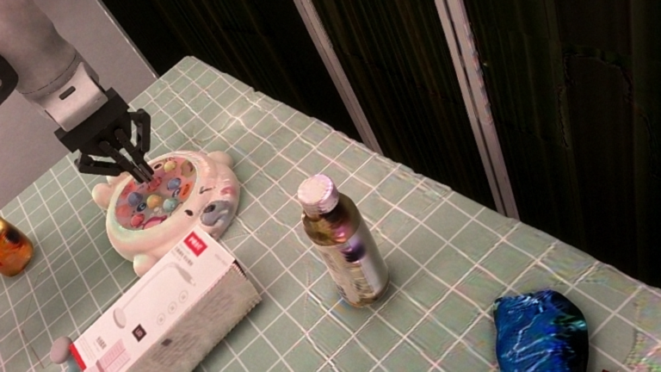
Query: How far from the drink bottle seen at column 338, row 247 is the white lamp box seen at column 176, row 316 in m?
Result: 0.216 m
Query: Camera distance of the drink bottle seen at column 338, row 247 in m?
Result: 0.618 m
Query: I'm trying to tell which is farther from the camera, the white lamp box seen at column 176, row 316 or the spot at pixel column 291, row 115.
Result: the spot at pixel column 291, row 115
